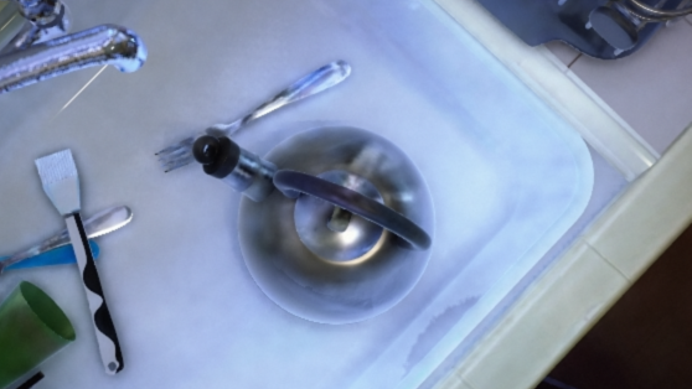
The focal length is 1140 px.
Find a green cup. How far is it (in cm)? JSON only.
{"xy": [13, 325], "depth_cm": 105.7}
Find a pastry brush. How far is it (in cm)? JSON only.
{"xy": [88, 271], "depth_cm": 111.5}
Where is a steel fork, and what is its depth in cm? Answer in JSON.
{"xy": [309, 86], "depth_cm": 114.7}
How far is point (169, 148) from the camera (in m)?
1.129
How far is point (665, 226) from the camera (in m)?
0.957
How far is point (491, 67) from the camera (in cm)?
100.7
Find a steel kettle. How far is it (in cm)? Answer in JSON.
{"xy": [277, 179], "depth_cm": 95.3}
